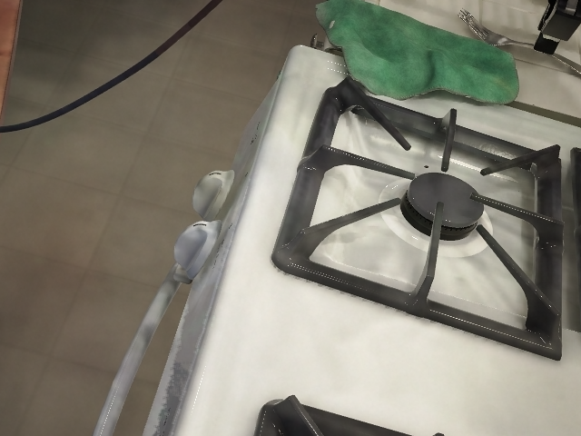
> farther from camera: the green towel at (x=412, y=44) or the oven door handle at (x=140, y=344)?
The green towel
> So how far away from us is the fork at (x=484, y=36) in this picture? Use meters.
1.16 m
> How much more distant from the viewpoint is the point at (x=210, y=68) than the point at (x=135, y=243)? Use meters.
0.52 m
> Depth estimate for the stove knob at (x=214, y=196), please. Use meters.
0.98 m
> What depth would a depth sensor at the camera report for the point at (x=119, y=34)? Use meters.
2.70 m
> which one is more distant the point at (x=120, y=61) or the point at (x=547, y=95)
The point at (x=120, y=61)
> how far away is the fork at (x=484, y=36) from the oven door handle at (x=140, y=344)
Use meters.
0.50 m
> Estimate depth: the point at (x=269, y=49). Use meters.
2.80 m
